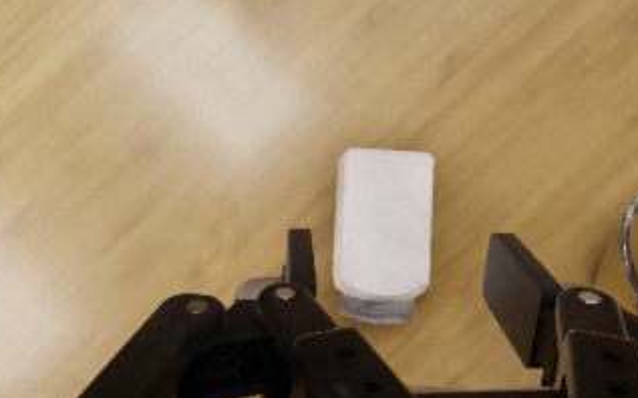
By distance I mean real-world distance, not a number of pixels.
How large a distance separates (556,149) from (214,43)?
159 mm

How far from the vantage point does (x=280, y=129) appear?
255 millimetres

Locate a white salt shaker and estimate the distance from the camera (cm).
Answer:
[397,262], 22.1 cm

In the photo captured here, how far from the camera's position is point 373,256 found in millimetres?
220

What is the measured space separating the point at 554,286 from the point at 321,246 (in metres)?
0.13

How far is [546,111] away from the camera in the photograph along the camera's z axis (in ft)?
0.85

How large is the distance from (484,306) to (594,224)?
0.202 ft

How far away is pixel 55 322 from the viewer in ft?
0.81

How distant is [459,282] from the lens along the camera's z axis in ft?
0.84

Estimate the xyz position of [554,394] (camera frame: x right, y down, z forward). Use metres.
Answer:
(0.040, 0.033, 0.099)

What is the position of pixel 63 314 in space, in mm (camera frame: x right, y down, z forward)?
(-113, 51, 249)

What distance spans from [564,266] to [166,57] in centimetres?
20.0

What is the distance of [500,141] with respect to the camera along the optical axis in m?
0.26

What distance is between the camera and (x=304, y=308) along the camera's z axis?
0.12m

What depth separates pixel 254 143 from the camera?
0.834ft
